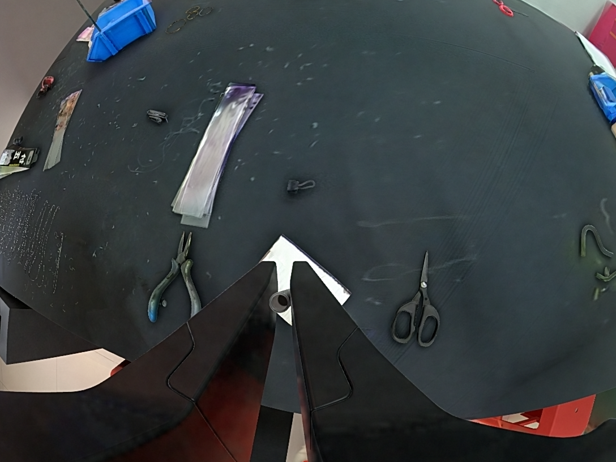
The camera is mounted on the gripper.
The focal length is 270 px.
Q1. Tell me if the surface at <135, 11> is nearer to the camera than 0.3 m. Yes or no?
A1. no

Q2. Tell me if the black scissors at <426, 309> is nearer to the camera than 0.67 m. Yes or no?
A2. yes

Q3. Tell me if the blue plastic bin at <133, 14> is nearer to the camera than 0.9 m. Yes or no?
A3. yes

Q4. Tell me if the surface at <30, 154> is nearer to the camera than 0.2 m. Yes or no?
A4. no

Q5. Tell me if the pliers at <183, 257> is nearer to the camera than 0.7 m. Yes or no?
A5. yes

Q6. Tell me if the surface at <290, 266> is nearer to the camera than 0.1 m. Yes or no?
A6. no

